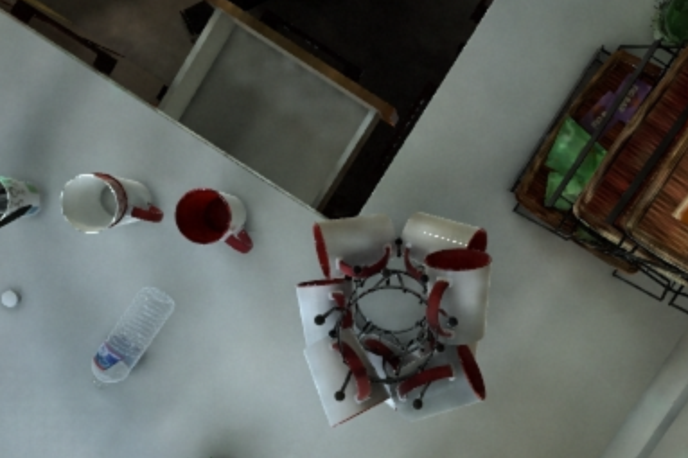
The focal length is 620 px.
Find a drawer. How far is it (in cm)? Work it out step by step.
Location: (293, 140)
Opposite edges: (193, 46), (358, 152)
Size in the image = sqrt((358 - 193)^2 + (152 - 46)^2) = 196 px
Physical size ≈ 36.2 cm
Depth = focal length * physical size / size in the image = 620 * 36.2 / 196 = 114.5 cm
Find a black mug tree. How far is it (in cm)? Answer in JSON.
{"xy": [421, 367], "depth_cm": 79.0}
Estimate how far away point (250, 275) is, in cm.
109.9
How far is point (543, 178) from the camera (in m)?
1.053
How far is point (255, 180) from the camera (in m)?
1.087
